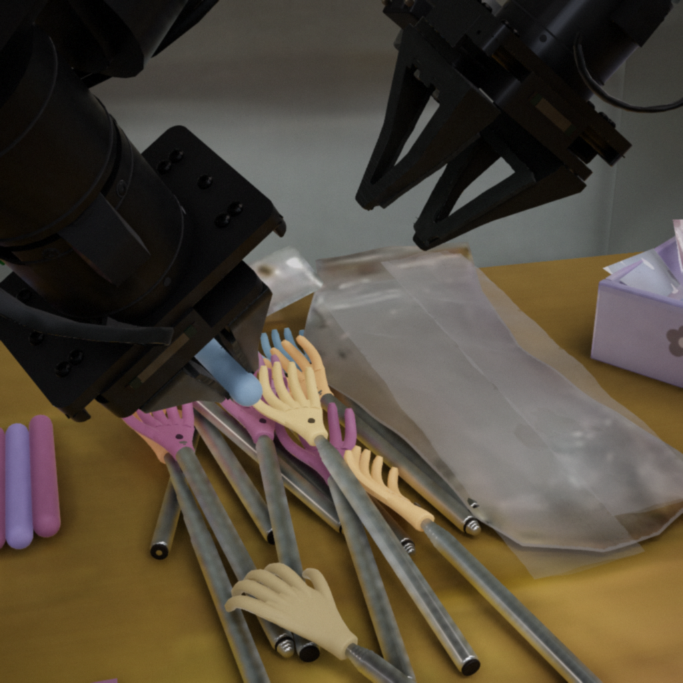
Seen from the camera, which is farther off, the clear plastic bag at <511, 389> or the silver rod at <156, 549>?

clear plastic bag

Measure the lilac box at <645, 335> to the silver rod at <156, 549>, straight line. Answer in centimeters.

33.4

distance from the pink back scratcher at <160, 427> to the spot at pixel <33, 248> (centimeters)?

25.8

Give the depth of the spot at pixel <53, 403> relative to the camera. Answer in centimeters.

38.2

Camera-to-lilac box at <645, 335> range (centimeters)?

69.3

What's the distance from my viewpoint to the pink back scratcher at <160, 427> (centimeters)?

59.0

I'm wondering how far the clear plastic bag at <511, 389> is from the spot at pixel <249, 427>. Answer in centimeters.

14.8

